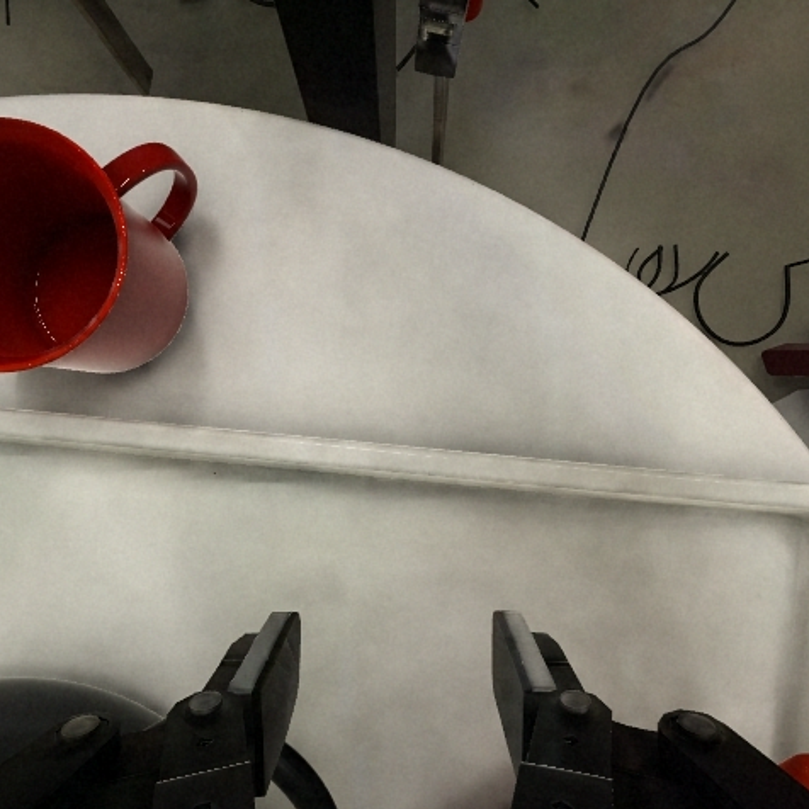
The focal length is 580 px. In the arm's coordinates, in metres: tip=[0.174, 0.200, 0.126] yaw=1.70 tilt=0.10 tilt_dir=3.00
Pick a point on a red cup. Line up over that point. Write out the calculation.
Red cup: at (55, 257)
Where the gripper would land: (395, 533)
Error right in the image ≈ -0.167 m
Error up in the image ≈ 0.137 m
Image right, in the arm's axes = (cos(yaw), sin(yaw)) = (cos(1.70), sin(1.70)) = (-0.129, 0.992)
Image up, in the arm's axes = (-sin(yaw), cos(yaw)) = (-0.992, -0.129)
Move = error right × image right + error up × image up = -0.167 × (-0.129, 0.992) + 0.137 × (-0.992, -0.129) = (-0.114, -0.183) m
Target = tip + move = (0.174, 0.200) + (-0.114, -0.183) = (0.060, 0.017) m
Distance to move = √((-0.114)² + (-0.183)²) = 0.216 m
Lined up to begin with (within 0.02 m)? 0.216 ≥ 0.02, so no
